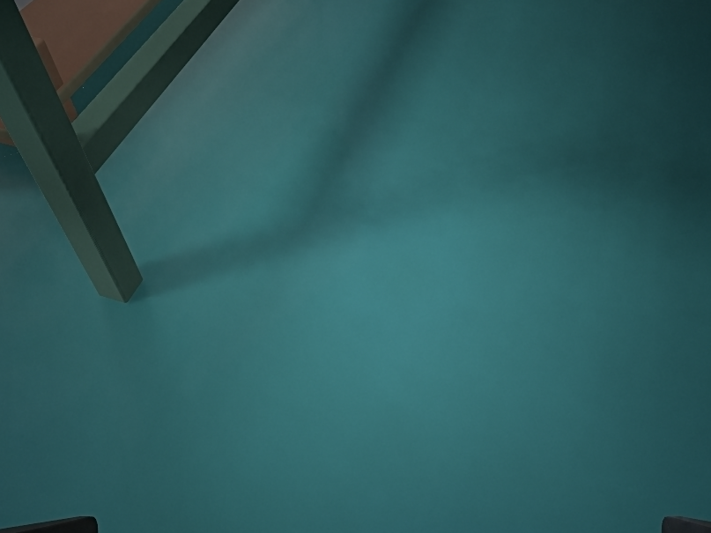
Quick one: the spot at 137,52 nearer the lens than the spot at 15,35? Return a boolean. false
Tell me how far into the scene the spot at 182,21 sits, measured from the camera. In this image, the depth of the spot at 182,21 is roughly 43.3 inches.
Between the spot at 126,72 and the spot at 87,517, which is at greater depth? Measured from the camera, the farther of the spot at 126,72 and the spot at 87,517 is the spot at 126,72.
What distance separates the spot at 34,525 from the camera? In camera coordinates, the spot at 34,525 has a depth of 4.1 inches.
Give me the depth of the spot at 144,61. The z-distance from the camera to the spot at 144,61 is 41.2 inches.
